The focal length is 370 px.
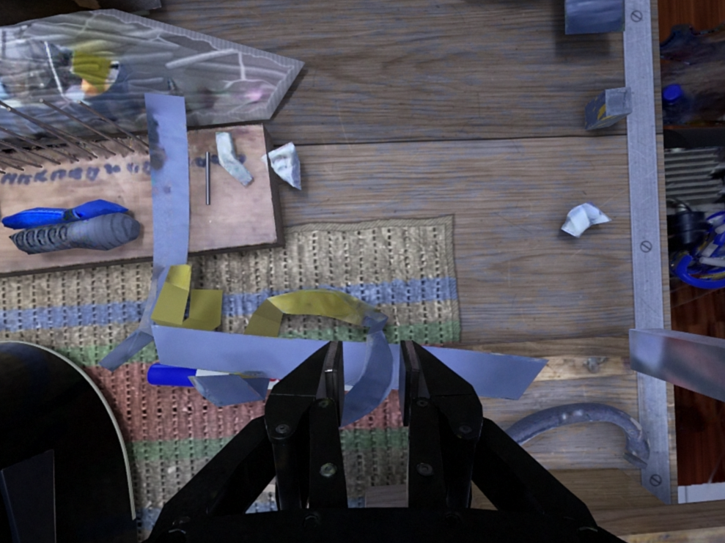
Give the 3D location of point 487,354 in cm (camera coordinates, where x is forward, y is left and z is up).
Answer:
(21.6, -7.2, -4.8)

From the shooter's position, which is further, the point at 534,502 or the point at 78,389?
the point at 78,389

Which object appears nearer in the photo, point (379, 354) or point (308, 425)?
point (308, 425)

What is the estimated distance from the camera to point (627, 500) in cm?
20.2

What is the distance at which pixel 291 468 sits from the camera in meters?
0.10

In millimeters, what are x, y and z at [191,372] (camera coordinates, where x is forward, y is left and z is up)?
(226, 103, -61)

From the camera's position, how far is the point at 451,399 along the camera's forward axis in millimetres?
114

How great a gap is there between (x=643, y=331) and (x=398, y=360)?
0.383 feet

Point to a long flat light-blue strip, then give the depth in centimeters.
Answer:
(292, 353), 20.5 centimeters

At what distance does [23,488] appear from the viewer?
0.542 ft

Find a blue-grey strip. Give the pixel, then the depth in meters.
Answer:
[168,215], 0.212 meters

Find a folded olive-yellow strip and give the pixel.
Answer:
(211, 308)

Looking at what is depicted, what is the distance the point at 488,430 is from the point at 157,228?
195 mm

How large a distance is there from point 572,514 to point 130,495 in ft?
0.83

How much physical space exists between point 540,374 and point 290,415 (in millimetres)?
181

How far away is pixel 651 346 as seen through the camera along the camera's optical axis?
154mm

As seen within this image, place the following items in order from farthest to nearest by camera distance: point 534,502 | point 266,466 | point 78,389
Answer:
point 78,389, point 266,466, point 534,502

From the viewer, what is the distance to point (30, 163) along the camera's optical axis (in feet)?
0.69

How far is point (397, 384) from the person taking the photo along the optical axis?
0.22 m

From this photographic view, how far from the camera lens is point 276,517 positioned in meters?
0.07
